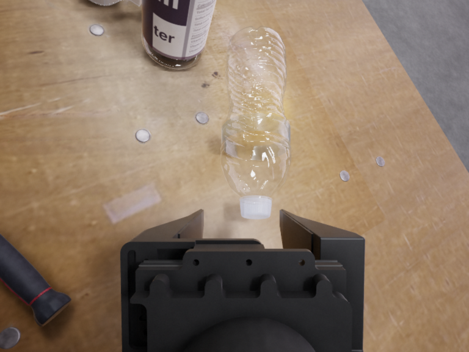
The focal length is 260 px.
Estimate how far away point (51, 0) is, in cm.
26.9
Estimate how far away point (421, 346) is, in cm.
27.8
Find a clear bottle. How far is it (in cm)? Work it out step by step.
Position in the image: (259, 115)
Edge pixels: (227, 113), (284, 112)
Size in pixels = √((284 - 227)² + (113 - 112)²) = 57 px
Real size ≈ 5.3 cm
Depth = focal length × real size / size in pixels = 260 × 5.3 / 57 = 24.2 cm
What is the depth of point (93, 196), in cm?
22.7
